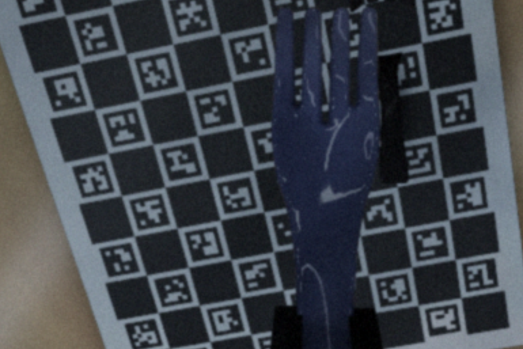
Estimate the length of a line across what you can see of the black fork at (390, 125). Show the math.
Physical span ~ 5.6 cm
Endpoints: (387, 54), (394, 183)
Span in the image = sqrt((394 - 387)**2 + (183 - 54)**2) = 129 px
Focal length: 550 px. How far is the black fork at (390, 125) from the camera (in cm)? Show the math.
Depth = focal length * physical span / span in the image = 550 * 5.6 / 129 = 23.9 cm
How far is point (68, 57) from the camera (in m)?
0.23
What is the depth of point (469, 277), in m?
0.25
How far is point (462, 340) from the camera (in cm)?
26.1
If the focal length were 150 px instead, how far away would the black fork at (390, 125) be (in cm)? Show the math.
Depth = focal length * physical span / span in the image = 150 * 5.6 / 129 = 6.5 cm
